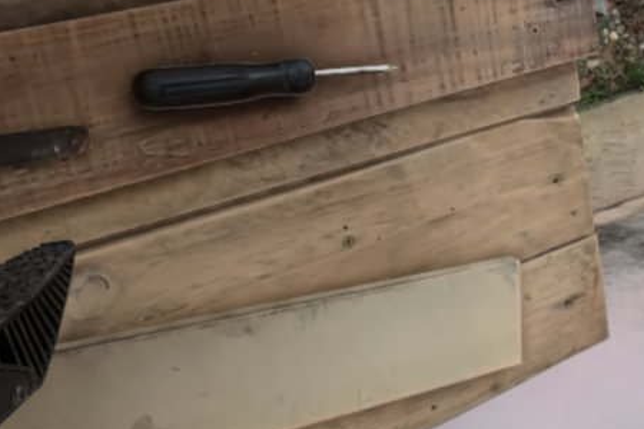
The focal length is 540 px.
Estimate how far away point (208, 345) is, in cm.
29.4
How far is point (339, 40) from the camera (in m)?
0.292
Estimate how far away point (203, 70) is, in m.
0.252
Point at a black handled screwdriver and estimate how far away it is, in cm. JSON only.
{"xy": [173, 90], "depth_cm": 24.6}
